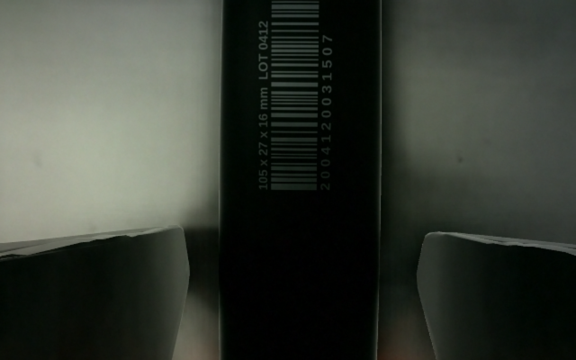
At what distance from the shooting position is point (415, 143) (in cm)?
9.4

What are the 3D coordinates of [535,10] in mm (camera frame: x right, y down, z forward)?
(42, -29, 89)

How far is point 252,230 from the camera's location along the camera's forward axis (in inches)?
3.13

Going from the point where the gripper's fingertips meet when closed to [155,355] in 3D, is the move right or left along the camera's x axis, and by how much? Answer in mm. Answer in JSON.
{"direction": "left", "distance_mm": 22}

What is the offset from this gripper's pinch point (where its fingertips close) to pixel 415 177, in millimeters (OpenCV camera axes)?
(20, -7, 6)

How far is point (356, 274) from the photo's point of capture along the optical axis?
81 mm

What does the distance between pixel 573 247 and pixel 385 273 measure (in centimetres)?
5.0

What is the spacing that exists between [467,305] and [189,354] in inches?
2.22

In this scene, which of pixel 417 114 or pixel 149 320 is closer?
pixel 149 320

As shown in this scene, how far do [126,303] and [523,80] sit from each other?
7.5 centimetres

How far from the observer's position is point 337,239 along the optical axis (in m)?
0.079

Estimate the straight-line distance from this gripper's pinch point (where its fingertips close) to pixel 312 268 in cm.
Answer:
1.2

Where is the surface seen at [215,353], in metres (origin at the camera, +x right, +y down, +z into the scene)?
(-0.014, 0.034, 0.102)

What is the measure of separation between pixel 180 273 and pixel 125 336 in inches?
1.05

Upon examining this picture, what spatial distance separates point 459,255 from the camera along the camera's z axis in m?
0.073

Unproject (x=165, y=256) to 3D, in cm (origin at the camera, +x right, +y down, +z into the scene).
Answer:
(-1.8, 1.1, 7.7)

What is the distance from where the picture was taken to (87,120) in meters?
0.093

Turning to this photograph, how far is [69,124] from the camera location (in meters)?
0.093

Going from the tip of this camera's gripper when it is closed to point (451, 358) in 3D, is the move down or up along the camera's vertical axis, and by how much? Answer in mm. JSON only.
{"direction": "down", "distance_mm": 20}

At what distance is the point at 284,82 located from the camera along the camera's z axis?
76 mm

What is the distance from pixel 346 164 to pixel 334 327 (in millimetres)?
26

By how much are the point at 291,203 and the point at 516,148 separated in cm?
4.4

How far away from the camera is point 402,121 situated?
9.3cm
